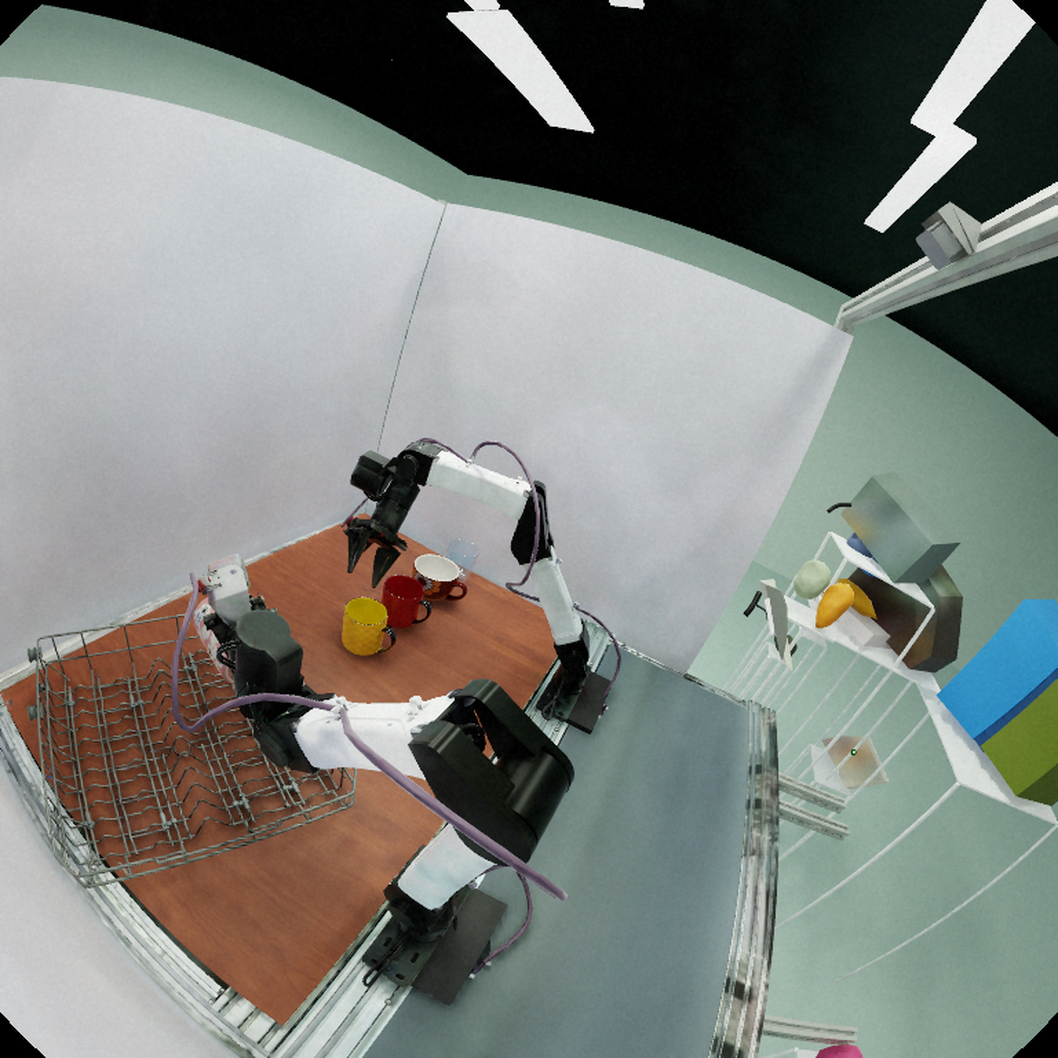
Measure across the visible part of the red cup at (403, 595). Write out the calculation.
Real size ≈ 11.6 cm
Opposite edges: (398, 574), (411, 625)
Apparent size = √((411 − 398)² + (625 − 574)²) = 53 px
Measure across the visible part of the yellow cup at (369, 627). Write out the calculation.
Real size ≈ 11.5 cm
Opposite edges: (369, 597), (369, 654)
Apparent size = 654 − 597 = 57 px
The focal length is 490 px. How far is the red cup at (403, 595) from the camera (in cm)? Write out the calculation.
Distance = focal length × real size ÷ apparent size = 490 × 11.6 ÷ 53 = 107.2 cm
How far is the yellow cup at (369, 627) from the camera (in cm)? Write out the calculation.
Distance = focal length × real size ÷ apparent size = 490 × 11.5 ÷ 57 = 98.9 cm
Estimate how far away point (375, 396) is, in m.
1.297
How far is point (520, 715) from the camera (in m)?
0.371
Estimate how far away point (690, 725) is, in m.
1.053
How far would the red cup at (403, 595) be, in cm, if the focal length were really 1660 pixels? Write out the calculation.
Distance = focal length × real size ÷ apparent size = 1660 × 11.6 ÷ 53 = 363.3 cm
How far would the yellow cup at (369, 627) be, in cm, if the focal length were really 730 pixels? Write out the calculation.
Distance = focal length × real size ÷ apparent size = 730 × 11.5 ÷ 57 = 147.3 cm
